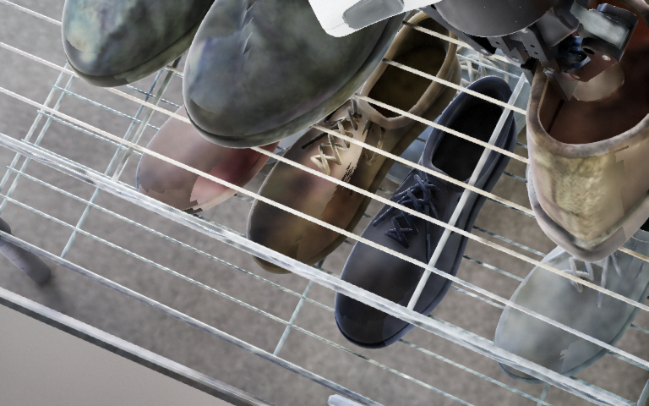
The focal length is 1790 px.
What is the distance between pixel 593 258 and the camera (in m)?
1.04

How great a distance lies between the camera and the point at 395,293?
1.55 meters

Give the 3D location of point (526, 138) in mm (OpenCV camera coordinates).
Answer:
(203, -65, 1799)

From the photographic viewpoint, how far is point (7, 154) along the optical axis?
194.1 cm

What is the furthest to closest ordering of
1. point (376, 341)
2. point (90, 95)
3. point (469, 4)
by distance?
point (90, 95), point (376, 341), point (469, 4)

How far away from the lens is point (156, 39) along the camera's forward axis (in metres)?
1.21

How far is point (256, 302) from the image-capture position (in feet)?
5.93

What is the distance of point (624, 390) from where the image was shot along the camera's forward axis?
5.527ft

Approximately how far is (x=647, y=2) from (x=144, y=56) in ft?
1.22

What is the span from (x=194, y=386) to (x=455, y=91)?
40.3cm

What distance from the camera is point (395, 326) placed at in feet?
5.14

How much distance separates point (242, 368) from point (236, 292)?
3.18 inches

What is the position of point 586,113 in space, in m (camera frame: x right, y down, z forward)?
(0.154, -0.052, 1.054)

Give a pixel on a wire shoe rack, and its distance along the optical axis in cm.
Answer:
(26, 260), 182.0 cm

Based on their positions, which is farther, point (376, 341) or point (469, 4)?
point (376, 341)

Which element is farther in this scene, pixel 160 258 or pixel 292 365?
pixel 160 258

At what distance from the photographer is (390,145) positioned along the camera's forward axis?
5.349 ft

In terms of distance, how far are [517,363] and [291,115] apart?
0.22m
